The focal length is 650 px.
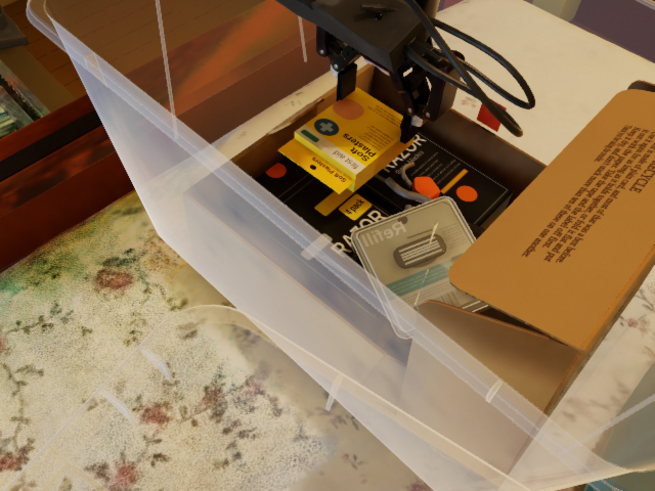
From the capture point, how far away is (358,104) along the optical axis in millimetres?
638

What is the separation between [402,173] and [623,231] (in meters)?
0.268

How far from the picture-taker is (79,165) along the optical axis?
641mm

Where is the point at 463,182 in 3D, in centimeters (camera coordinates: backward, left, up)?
(-67.3, -14.0, 6.5)

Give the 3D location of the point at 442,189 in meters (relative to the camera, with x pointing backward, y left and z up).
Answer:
(-0.665, -0.117, 0.057)

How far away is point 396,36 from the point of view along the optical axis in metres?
0.429

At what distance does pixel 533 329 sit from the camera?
0.628 m

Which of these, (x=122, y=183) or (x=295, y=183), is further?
(x=122, y=183)

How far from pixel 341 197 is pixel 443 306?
273 millimetres

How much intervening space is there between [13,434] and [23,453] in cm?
2.0

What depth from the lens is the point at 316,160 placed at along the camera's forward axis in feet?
1.970

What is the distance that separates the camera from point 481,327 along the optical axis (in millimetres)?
390

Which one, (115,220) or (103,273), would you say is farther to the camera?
(115,220)

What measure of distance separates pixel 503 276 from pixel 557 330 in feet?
0.167

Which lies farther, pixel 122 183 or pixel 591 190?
pixel 122 183

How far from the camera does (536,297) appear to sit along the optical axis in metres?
0.386

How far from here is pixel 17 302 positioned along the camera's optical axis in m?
0.630
